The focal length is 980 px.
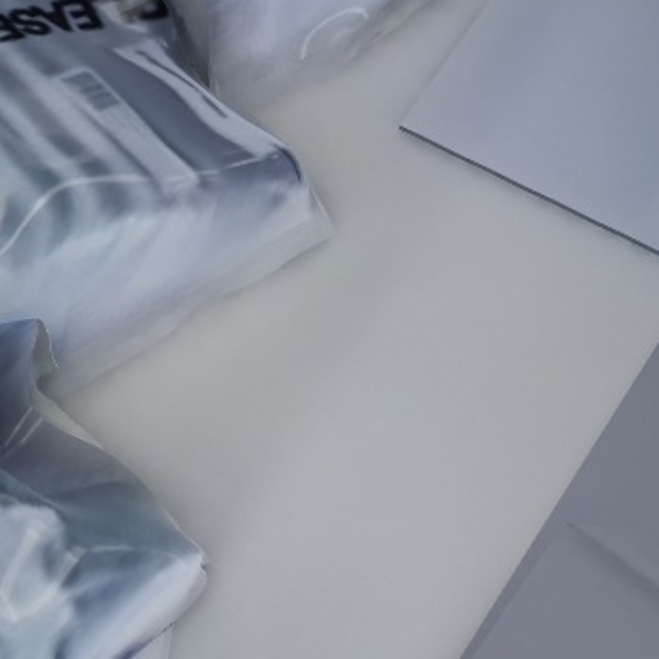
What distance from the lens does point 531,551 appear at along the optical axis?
19.41 inches

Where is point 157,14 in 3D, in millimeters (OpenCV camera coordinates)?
(-104, -190, 581)

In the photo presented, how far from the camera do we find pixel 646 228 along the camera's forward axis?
1.959 ft

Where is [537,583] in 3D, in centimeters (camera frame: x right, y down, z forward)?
(8.7, 10.6, 42.0)

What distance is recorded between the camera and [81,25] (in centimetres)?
55.3

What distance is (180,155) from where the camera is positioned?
0.509 m

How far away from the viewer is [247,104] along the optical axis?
0.609 m

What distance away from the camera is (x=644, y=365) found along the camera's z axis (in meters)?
0.553

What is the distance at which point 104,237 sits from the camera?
47.8 centimetres

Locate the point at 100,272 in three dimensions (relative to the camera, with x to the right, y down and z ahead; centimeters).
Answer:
(-11.4, -2.9, 48.5)

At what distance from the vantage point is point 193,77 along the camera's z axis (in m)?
0.583

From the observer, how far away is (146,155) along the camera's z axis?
0.495m
